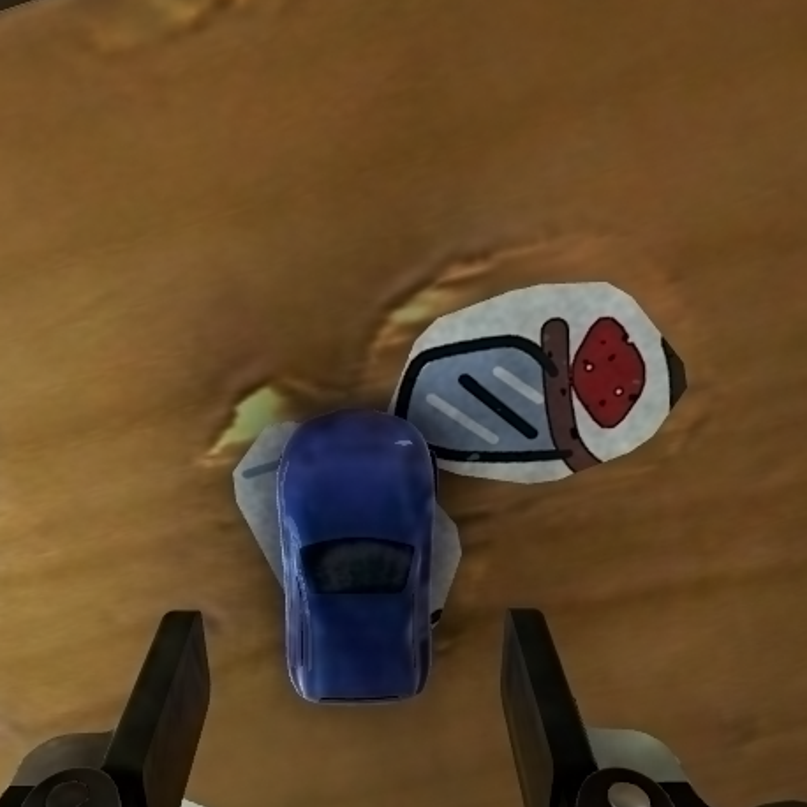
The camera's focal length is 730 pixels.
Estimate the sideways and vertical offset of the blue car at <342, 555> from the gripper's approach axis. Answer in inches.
0.1 inches left; 0.5 inches up
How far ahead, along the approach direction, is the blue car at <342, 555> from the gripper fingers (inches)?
0.4 inches
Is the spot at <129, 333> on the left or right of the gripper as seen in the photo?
Left
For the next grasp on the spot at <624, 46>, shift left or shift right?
Right
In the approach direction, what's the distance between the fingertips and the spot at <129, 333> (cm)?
2.7 centimeters
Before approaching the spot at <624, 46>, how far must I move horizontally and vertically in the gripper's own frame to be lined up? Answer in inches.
1.8 inches right; 4.0 inches up
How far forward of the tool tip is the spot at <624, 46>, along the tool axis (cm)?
2.6 centimeters
